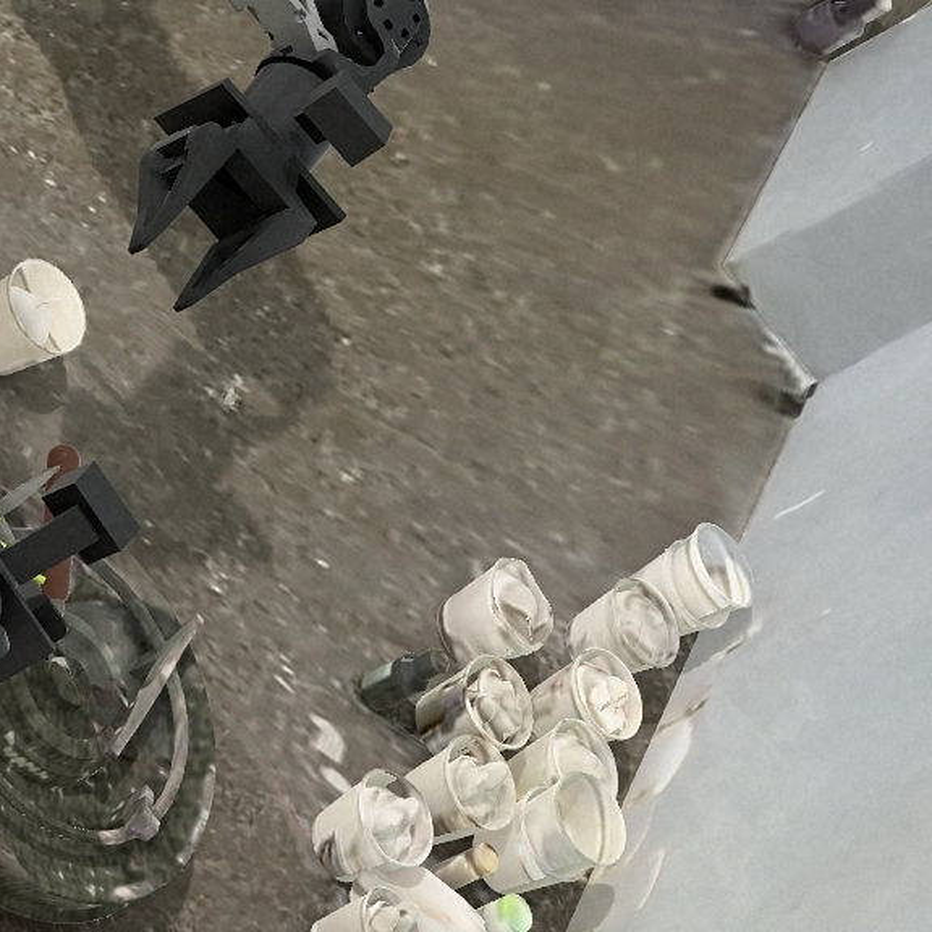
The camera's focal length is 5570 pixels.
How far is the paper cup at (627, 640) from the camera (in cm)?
347.3
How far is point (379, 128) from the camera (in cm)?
297.5
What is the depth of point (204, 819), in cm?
307.7
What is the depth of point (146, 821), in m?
2.997
